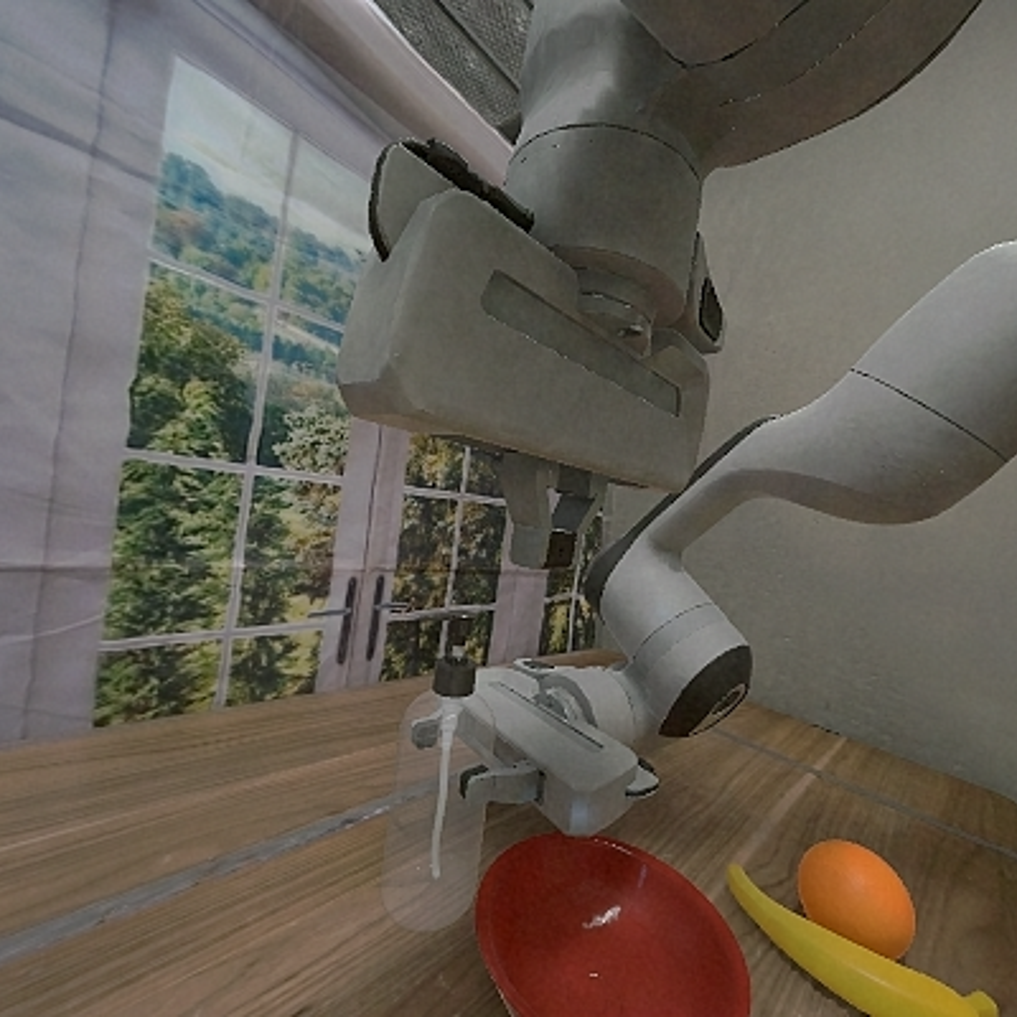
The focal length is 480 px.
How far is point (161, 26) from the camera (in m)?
0.47
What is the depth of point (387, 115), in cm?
64.9
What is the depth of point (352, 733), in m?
0.58
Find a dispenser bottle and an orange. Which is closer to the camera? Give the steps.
Dispenser bottle: at (448, 736), depth ≈ 32.2 cm
Orange: at (845, 906), depth ≈ 35.8 cm
Depths: 32.2 < 35.8
Closer to the camera: dispenser bottle
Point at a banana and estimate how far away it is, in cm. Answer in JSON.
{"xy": [802, 939], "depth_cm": 34.9}
